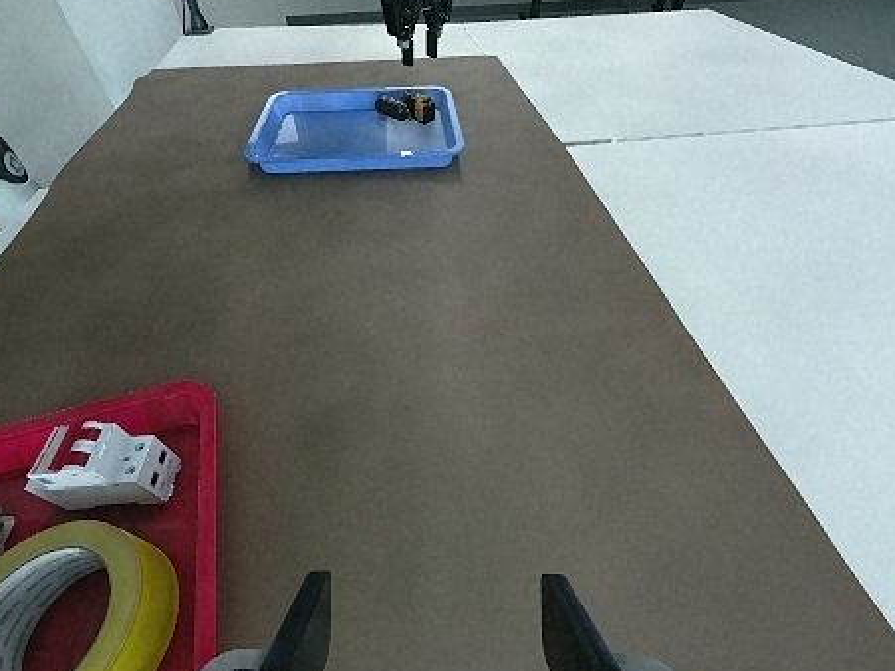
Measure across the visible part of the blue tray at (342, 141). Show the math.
Physical size ~ 33.2 cm
Edges: (252, 133), (460, 125)
Size in pixels = sqrt((460 - 252)**2 + (133 - 125)**2) = 208 px
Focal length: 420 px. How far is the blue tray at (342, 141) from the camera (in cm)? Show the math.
Distance from the camera = focal length * physical size / size in pixels = 420 * 33.2 / 208 = 67.0 cm
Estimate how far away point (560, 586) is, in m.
0.10
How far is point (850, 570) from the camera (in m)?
0.29
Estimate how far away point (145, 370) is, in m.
0.41
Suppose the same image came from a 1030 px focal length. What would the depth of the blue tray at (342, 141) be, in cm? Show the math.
Distance from the camera = focal length * physical size / size in pixels = 1030 * 33.2 / 208 = 164.4 cm
